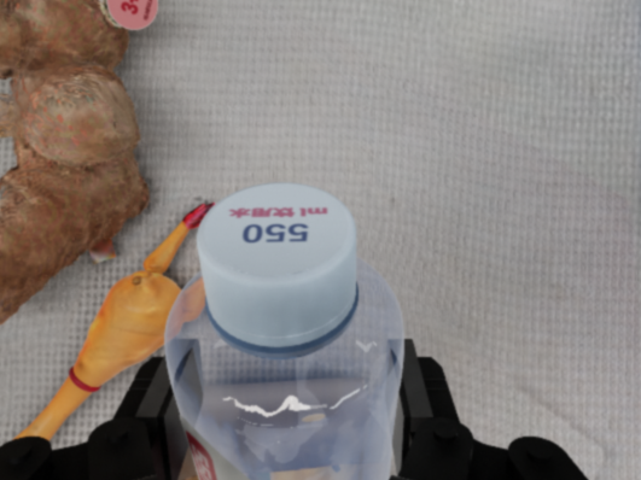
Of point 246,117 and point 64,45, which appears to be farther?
point 246,117

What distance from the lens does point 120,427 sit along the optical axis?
12.7 centimetres

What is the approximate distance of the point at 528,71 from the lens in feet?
2.035

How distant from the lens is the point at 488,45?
2.045 ft

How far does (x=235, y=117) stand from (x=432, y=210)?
22.4 centimetres

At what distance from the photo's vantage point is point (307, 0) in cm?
62.9

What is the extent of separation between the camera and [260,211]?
0.124 meters

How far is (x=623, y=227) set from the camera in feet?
1.979

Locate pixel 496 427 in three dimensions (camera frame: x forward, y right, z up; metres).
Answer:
(0.586, 0.174, -0.185)

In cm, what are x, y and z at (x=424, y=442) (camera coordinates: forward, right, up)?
(12.4, 2.2, -4.2)

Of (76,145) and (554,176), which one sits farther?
(554,176)

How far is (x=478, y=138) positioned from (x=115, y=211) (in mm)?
364

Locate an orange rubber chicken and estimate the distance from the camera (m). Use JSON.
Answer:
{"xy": [135, 321], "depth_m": 0.536}

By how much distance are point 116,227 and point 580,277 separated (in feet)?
1.496

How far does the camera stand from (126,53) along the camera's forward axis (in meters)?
0.623

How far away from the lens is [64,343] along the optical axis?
0.595m

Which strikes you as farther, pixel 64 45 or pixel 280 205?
pixel 64 45

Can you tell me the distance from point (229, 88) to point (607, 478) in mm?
543
